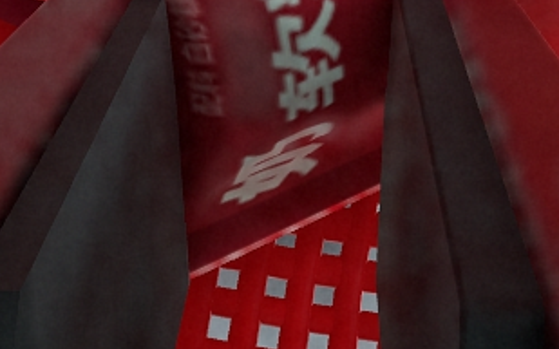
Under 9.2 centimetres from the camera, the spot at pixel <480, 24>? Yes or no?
Yes.
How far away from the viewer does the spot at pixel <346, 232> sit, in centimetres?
11.3 centimetres.
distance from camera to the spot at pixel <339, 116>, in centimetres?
8.9 centimetres.
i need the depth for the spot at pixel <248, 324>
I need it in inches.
4.3 inches.
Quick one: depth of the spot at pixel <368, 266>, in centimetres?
11.3 centimetres.
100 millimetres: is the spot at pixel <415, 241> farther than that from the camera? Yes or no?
No.
